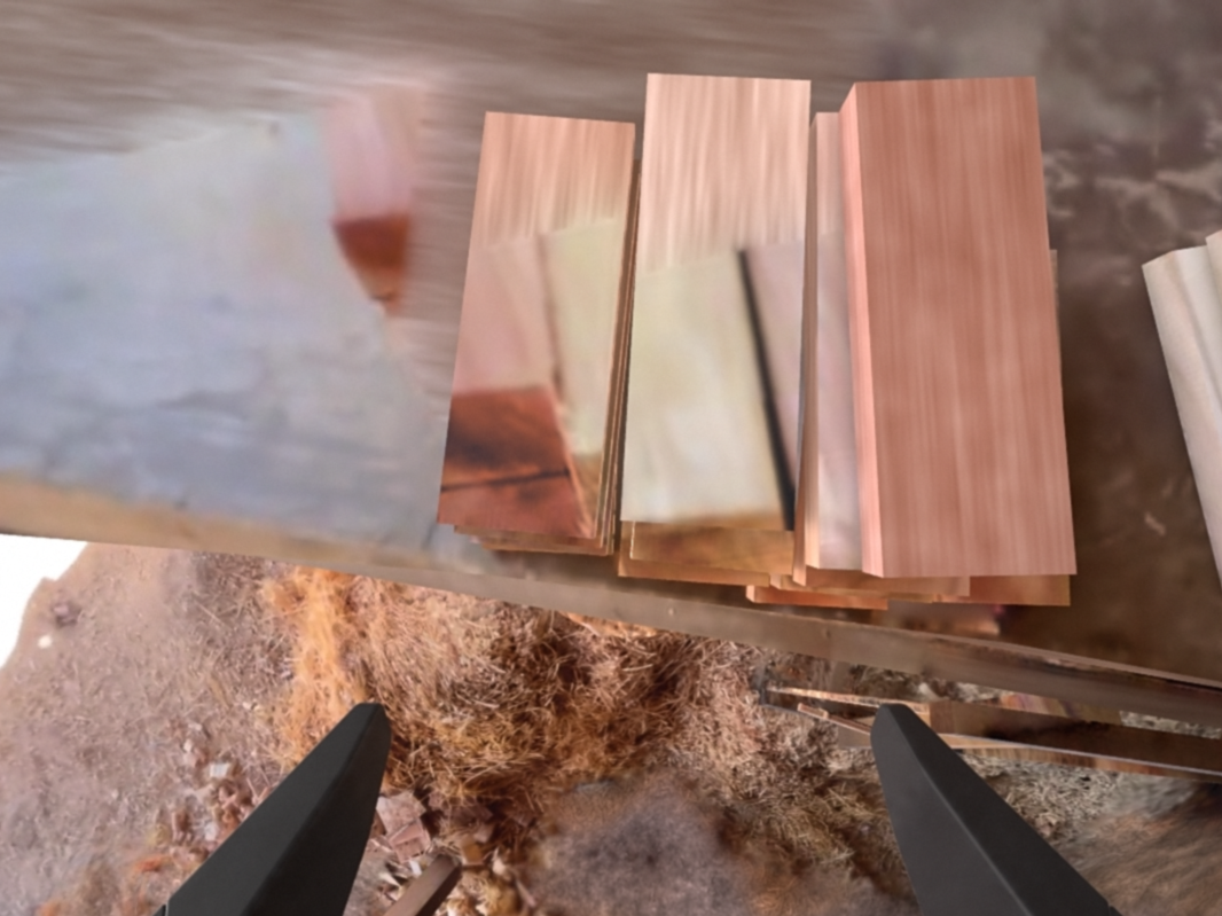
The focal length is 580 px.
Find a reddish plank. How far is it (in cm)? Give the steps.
Pixel: (957, 323)
Edges: (942, 79), (969, 576)
Size in pixels = √((969 − 942)² + (576 − 79)²) = 498 px
True size ≈ 19.8 cm
Depth = focal length × true size / size in pixels = 580 × 19.8 / 498 = 23.1 cm
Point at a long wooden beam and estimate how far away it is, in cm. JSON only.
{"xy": [1043, 722], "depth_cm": 32.4}
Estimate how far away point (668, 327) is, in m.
0.247
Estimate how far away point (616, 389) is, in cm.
28.5
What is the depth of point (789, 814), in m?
0.951
